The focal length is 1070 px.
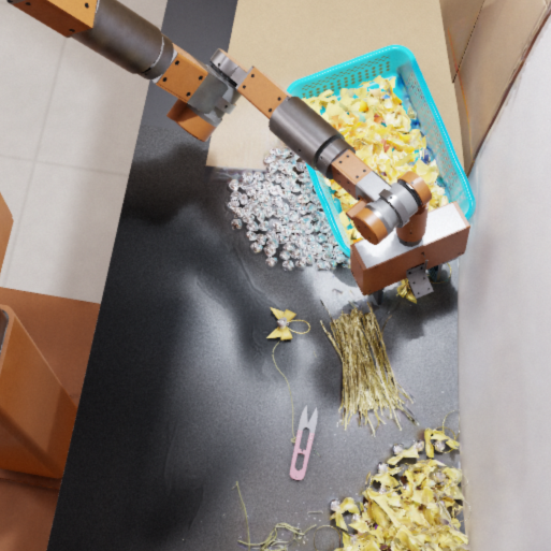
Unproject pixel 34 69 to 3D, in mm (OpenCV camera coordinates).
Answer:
(-572, -490, 2552)

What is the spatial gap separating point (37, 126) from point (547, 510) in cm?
171.1

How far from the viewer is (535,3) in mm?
1292

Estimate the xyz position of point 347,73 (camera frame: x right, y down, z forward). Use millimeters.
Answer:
(109, -307, 1652)

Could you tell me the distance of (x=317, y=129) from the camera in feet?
4.479

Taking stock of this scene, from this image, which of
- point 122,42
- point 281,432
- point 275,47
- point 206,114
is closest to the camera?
point 122,42

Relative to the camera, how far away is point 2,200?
122.5cm

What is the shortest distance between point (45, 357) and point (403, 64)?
888 millimetres

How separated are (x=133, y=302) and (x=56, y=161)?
0.975 metres

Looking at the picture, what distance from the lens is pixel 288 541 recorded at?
4.873 feet

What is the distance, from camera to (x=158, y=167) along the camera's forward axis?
1.671m

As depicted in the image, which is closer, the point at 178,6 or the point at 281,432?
the point at 281,432

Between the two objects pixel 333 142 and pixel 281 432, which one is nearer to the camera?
pixel 333 142

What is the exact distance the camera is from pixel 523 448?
1245 millimetres

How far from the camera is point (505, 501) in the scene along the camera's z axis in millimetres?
1334

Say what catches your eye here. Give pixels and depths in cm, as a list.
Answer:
- turquoise plastic basket (349, 75): 165.9 cm

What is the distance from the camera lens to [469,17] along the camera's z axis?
1.588m

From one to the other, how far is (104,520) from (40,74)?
1376 millimetres
